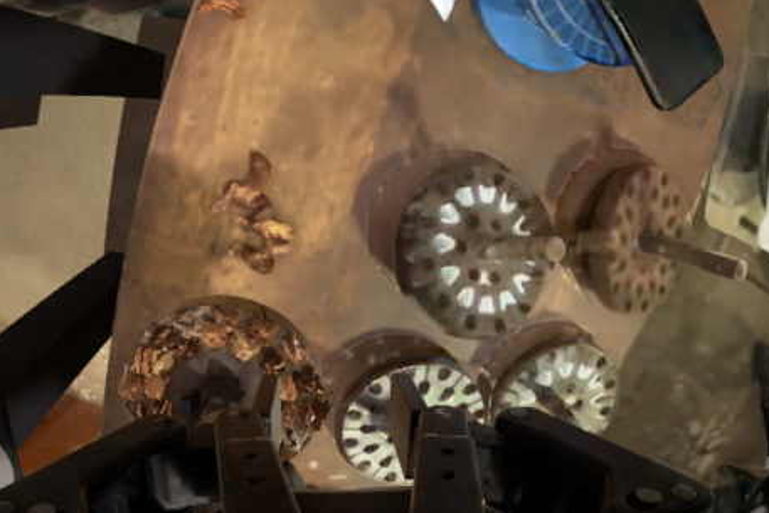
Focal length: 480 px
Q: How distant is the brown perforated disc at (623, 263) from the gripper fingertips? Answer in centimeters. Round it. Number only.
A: 36
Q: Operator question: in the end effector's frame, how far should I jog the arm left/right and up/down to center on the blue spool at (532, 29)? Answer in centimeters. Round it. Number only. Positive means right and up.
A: 17, 23
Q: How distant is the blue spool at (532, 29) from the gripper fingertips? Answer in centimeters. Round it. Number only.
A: 35
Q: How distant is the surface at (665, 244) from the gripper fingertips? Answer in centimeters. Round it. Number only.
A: 35
